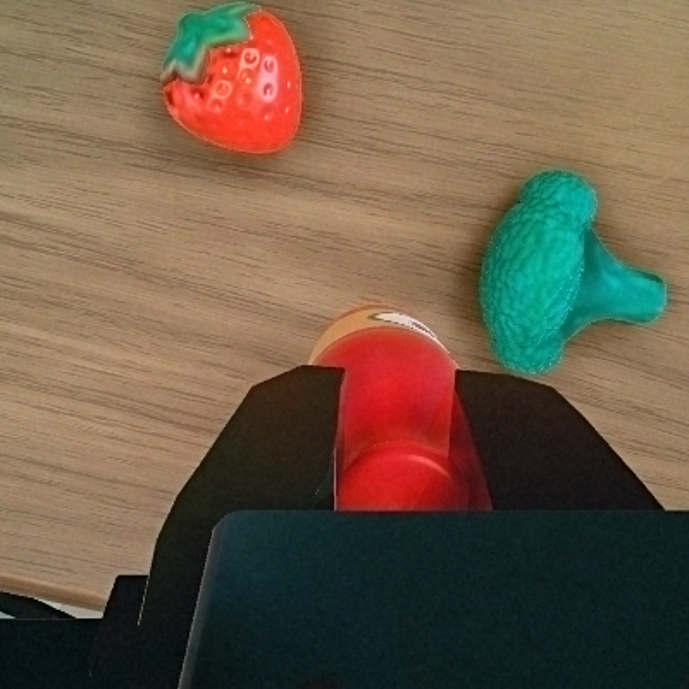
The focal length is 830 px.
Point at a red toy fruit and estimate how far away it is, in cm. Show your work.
Location: (254, 86)
Endpoints: (160, 77), (301, 77)
Span in pixels = 301 - 160 = 141 px
Real span: about 3.7 cm
Distance from the camera = focal length * real span / span in pixels = 830 * 3.7 / 141 = 21.8 cm
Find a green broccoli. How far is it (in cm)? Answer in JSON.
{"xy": [538, 291], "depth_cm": 22.6}
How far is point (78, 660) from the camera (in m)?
0.077
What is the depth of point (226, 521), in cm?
4.3
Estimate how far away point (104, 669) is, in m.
0.072
